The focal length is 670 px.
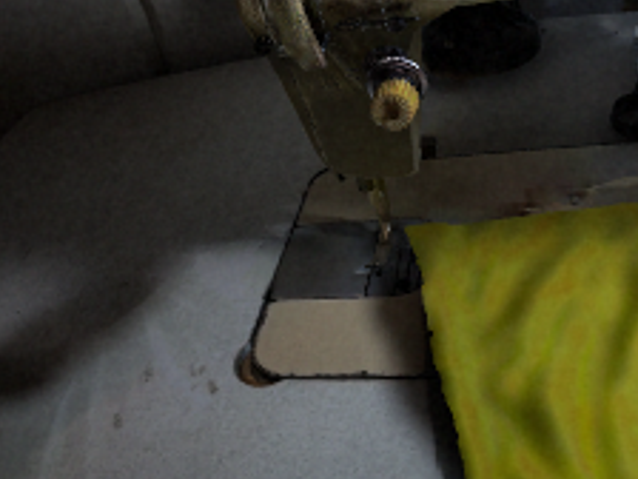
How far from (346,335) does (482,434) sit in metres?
0.099

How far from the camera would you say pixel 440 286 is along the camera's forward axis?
1.129 ft

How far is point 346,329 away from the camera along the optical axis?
0.345 m

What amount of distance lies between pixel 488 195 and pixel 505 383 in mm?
148

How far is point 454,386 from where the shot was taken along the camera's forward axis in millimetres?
287

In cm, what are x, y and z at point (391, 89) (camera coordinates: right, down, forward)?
(2.7, -5.5, 24.0)

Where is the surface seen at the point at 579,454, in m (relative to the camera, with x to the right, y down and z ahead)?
(0.105, 0.087, 0.246)

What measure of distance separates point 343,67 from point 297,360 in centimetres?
15.0

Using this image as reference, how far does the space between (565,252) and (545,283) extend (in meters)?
0.026

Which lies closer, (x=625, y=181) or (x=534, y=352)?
(x=534, y=352)

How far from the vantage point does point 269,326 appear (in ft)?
1.188

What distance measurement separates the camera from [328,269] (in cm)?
38.5

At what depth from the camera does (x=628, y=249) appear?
32.4 centimetres

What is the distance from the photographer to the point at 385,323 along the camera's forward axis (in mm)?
341

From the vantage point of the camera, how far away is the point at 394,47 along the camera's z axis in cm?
26.0
